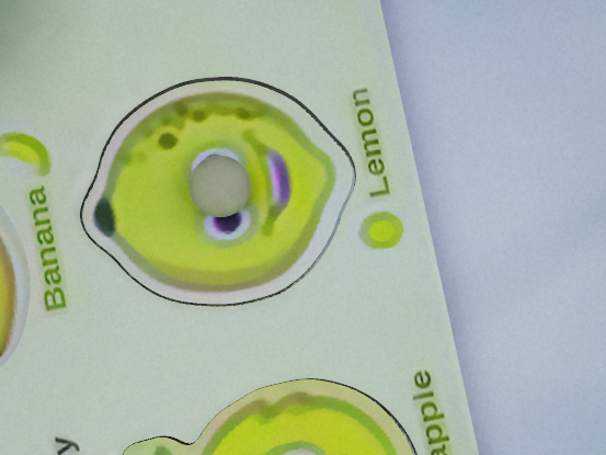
In camera coordinates, point (431,302) has a depth of 377 mm.
The distance from the camera to point (203,228) comes out to 377 mm.
Point (34,60) appears at a camera distance of 381 mm.
Point (446,157) sits 390 mm from the camera.
In this image, the depth of point (397,409) is roughly 373 mm.
